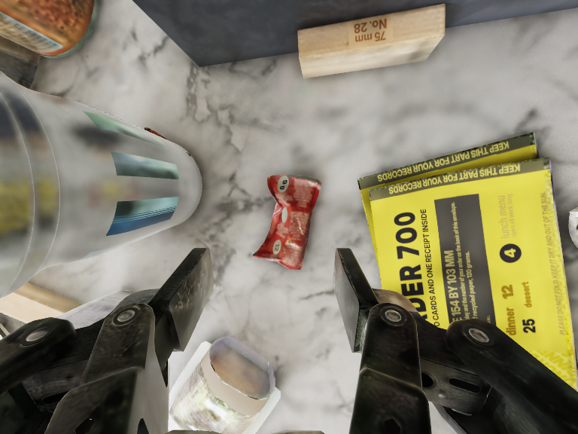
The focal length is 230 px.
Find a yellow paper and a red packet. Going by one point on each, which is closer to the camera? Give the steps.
Yellow paper: pixel (530, 151), depth ≈ 13.7 cm
Red packet: pixel (281, 249), depth ≈ 15.8 cm
Depths: 13.7 < 15.8
Closer: yellow paper
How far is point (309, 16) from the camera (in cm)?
12.1
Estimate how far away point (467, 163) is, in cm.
14.4
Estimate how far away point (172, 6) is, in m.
0.112
